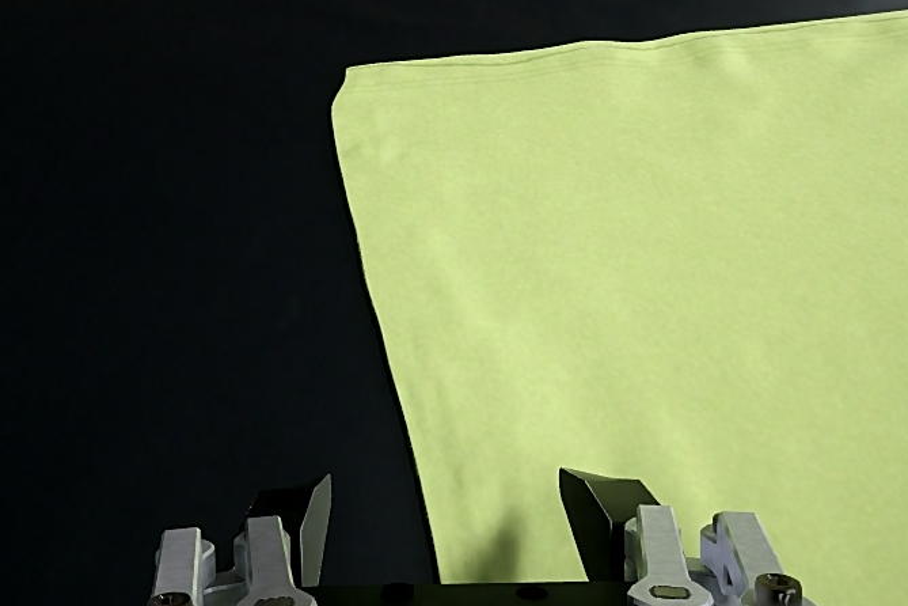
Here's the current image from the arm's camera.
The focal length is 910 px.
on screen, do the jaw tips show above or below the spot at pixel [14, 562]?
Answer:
In the picture, the jaw tips are above the spot at pixel [14, 562].
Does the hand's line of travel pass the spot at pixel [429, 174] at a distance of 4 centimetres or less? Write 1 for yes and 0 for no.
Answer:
0
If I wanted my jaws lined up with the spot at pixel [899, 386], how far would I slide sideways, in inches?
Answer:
The left-right offset of the spot at pixel [899, 386] with respect to the end effector is 5 inches to the right.
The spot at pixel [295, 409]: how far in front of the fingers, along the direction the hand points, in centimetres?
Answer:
Counting only the direction the gripper points, the spot at pixel [295, 409] is ahead of the jaw tips by 4 centimetres.
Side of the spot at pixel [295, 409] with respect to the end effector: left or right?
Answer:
In this image, the spot at pixel [295, 409] sits on the gripper's left.
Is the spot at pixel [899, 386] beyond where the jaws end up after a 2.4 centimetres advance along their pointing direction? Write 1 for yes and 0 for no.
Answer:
1
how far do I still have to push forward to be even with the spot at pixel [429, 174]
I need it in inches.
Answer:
The fingertips would come level with the spot at pixel [429, 174] after a forward move of 5 inches.
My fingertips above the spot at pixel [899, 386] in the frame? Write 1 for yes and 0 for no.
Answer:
0.
